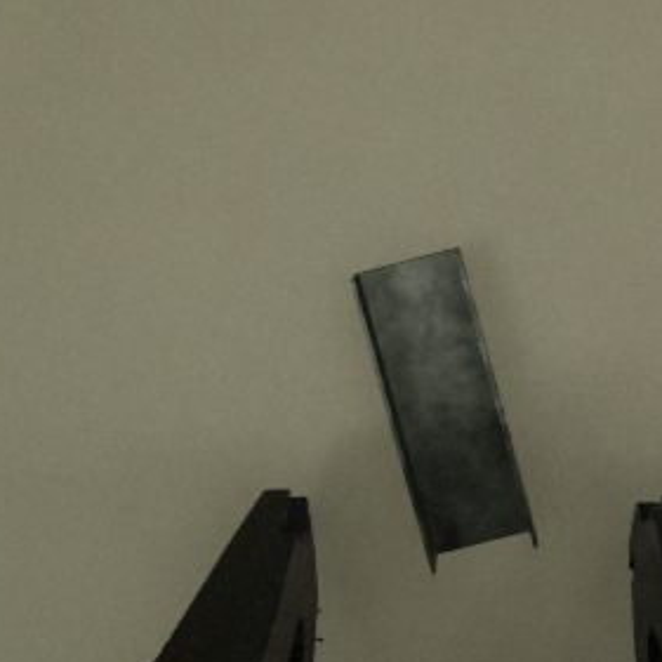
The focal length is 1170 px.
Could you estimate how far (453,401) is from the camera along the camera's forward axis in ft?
0.435

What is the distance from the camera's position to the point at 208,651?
99 mm

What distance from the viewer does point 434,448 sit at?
0.440 ft

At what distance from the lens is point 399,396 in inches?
5.24

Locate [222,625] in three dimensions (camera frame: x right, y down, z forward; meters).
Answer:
(-0.009, 0.025, 0.103)

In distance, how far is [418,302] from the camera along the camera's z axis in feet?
0.428

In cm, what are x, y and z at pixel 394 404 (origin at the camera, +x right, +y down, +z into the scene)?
(0.7, 0.8, 13.3)

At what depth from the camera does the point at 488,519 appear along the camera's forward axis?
0.135 metres

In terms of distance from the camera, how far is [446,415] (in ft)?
0.436

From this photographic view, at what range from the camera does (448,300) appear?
0.427 feet

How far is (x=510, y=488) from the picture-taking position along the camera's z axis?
13.4cm
